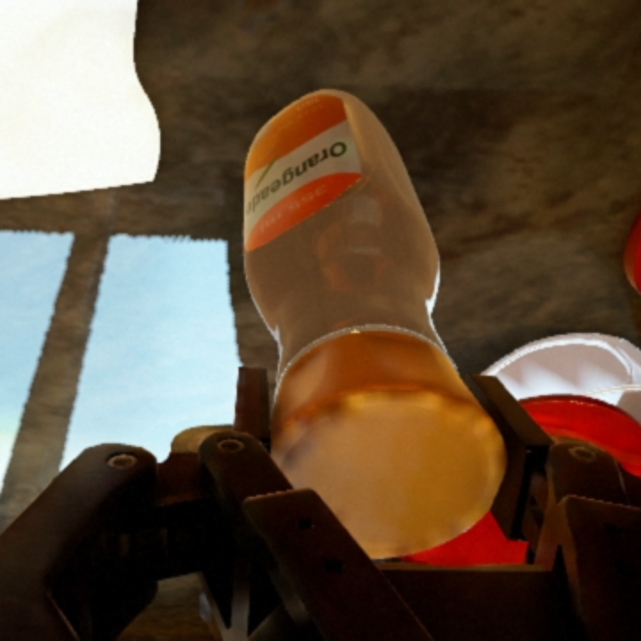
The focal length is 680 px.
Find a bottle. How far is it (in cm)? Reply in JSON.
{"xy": [371, 248], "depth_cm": 17.9}
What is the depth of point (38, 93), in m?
0.324
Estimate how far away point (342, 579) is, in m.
0.082
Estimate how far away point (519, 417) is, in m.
0.143
